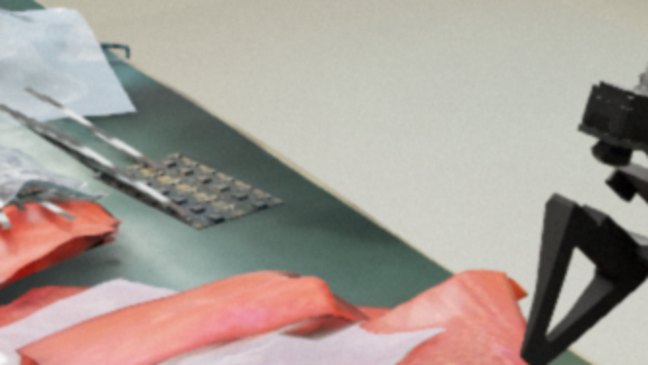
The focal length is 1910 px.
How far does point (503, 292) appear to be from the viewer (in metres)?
1.078

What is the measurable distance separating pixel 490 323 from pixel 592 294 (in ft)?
0.426

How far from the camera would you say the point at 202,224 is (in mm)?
1281

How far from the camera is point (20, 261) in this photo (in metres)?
1.174

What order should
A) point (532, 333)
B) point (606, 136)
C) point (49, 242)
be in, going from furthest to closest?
point (49, 242)
point (532, 333)
point (606, 136)

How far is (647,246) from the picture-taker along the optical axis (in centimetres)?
91.0

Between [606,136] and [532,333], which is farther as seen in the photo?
[532,333]

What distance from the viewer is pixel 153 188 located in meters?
1.348

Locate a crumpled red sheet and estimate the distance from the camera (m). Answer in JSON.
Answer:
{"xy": [2, 253], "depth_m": 1.189}

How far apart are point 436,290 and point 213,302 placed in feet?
0.427

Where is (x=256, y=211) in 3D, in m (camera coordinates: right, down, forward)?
(-0.046, 0.020, 1.303)

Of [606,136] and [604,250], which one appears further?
[604,250]

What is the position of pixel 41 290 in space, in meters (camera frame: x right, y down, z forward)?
(-0.175, 0.067, 1.180)

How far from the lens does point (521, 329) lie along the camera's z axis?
1.033m

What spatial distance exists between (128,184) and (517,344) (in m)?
0.414

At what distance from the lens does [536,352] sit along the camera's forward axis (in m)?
0.896

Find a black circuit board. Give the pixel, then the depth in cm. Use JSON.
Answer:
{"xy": [204, 199], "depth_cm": 132.4}

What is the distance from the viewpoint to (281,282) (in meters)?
1.076
